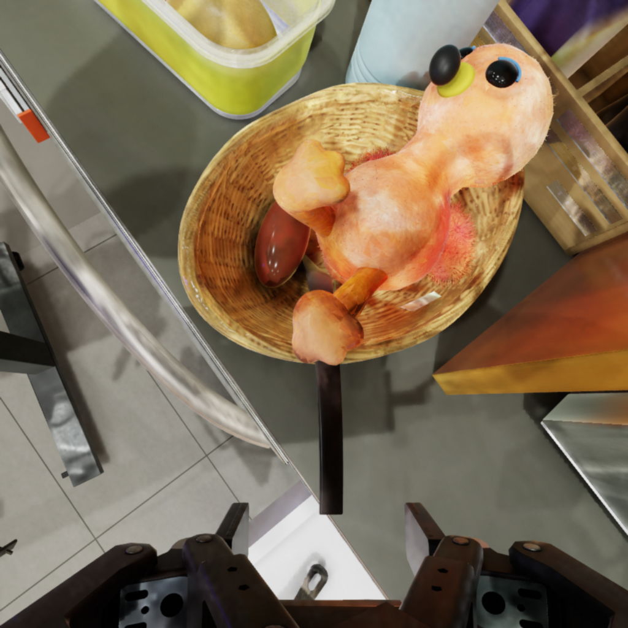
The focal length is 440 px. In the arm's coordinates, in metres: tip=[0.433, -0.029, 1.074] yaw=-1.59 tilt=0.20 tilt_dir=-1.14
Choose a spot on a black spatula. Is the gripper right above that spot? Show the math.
Black spatula: at (335, 452)
Where the gripper would land: (246, 419)
Offset right in the picture ≈ 0.015 m
Offset up in the picture ≈ 0.023 m (as if seen from straight overhead; perspective puts the point's pixel below the landing spot)
Picture right, in the arm's axes = (cos(yaw), sin(yaw)) = (cos(-1.59), sin(-1.59)) = (-0.019, -1.000)
Picture up, in the arm's axes = (-sin(yaw), cos(yaw)) = (1.000, -0.019)
Move = offset right × picture right + offset up × picture up = 0.015 × (-0.019, -1.000) + 0.023 × (1.000, -0.019) = (0.023, -0.015) m
New position = tip + move = (0.433, -0.029) + (0.023, -0.015) = (0.456, -0.044) m
Distance to move = √(0.023² + (-0.015)²) = 0.027 m
Lined up (within 0.02 m)? 0.027 ≥ 0.02, so no
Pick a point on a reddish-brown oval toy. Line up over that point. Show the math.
Reddish-brown oval toy: at (283, 247)
Where the gripper would land: (246, 419)
Offset right in the picture ≈ -0.010 m (as if seen from straight overhead; perspective puts the point's pixel right of the landing spot)
Offset up in the picture ≈ 0.147 m
Picture right, in the arm's axes = (cos(yaw), sin(yaw)) = (cos(-1.59), sin(-1.59)) = (-0.019, -1.000)
Picture up, in the arm's axes = (-sin(yaw), cos(yaw)) = (1.000, -0.019)
Move = offset right × picture right + offset up × picture up = -0.010 × (-0.019, -1.000) + 0.147 × (1.000, -0.019) = (0.147, 0.007) m
New position = tip + move = (0.433, -0.029) + (0.147, 0.007) = (0.580, -0.022) m
Distance to move = √(0.147² + 0.007²) = 0.147 m
Lined up before the move (within 0.02 m)? 0.147 ≥ 0.02, so no
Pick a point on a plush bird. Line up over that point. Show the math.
Plush bird: at (367, 230)
Where the gripper would land: (246, 419)
Offset right in the picture ≈ 0.024 m
Offset up in the picture ≈ 0.133 m
Picture right, in the arm's axes = (cos(yaw), sin(yaw)) = (cos(-1.59), sin(-1.59)) = (-0.019, -1.000)
Picture up, in the arm's axes = (-sin(yaw), cos(yaw)) = (1.000, -0.019)
Move = offset right × picture right + offset up × picture up = 0.024 × (-0.019, -1.000) + 0.133 × (1.000, -0.019) = (0.133, -0.027) m
New position = tip + move = (0.433, -0.029) + (0.133, -0.027) = (0.566, -0.056) m
Distance to move = √(0.133² + (-0.027)²) = 0.136 m
Lined up before the move (within 0.02 m)? 0.136 ≥ 0.02, so no
